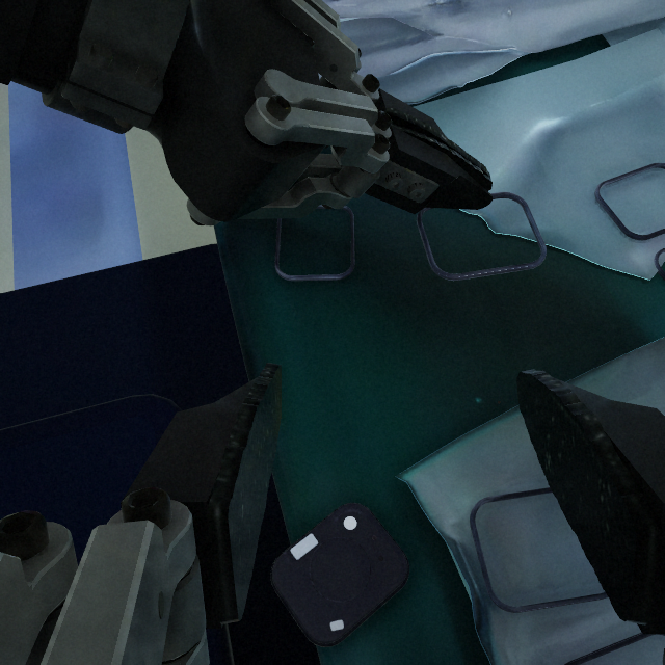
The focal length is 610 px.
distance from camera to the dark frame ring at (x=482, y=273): 8.6 inches.
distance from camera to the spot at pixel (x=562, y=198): 11.4 inches.
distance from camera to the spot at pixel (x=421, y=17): 12.5 inches.
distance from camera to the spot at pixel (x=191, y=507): 3.0 inches.
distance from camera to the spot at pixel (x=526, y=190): 11.5 inches.
